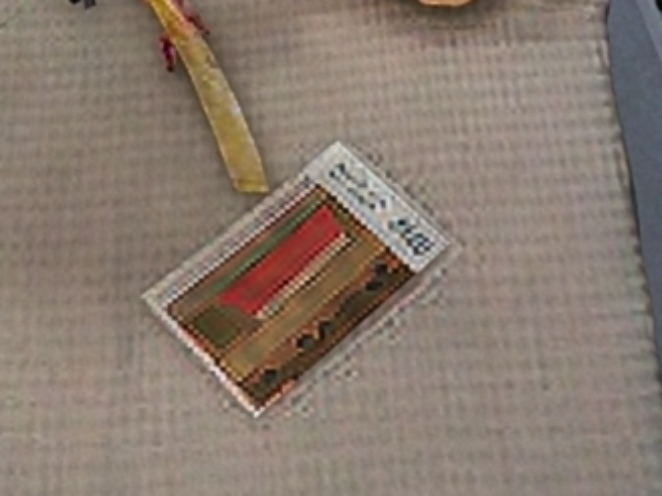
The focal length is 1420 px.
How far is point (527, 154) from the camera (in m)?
0.761
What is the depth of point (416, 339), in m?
0.706
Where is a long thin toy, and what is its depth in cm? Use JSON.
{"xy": [188, 45], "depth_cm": 80.6}
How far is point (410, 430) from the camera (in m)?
0.679
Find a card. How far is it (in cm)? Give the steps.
Position in the image: (313, 281)
Edges: (196, 358), (388, 187)
Apparent size = sqrt((388 - 196)^2 + (358 - 187)^2) = 257 px
Physical size: about 13.8 cm
Depth = focal length * physical size / apparent size = 1420 * 13.8 / 257 = 76.2 cm
